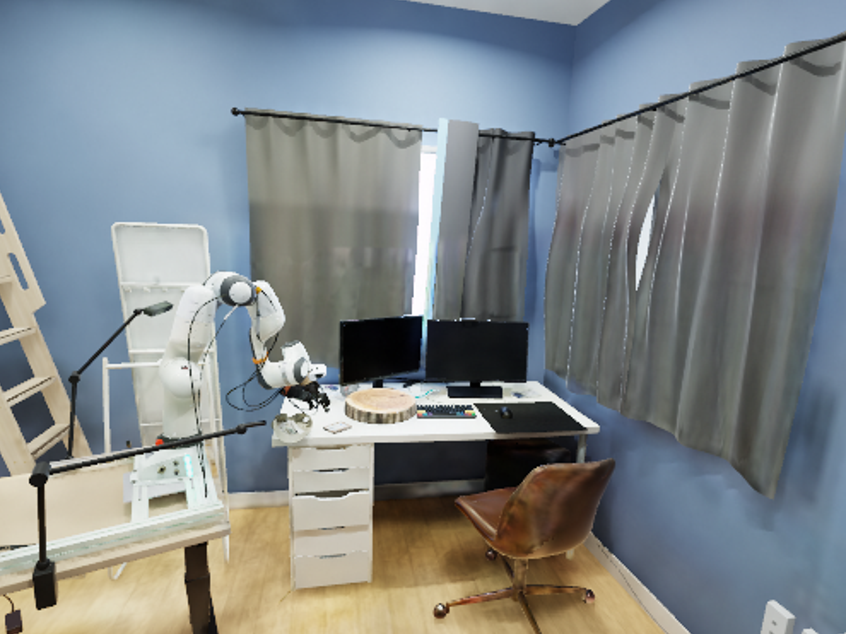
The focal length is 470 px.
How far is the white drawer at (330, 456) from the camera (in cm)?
198.5
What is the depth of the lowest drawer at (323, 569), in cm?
206.9
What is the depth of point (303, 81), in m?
2.406
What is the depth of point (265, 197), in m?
2.409
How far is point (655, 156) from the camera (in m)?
1.902
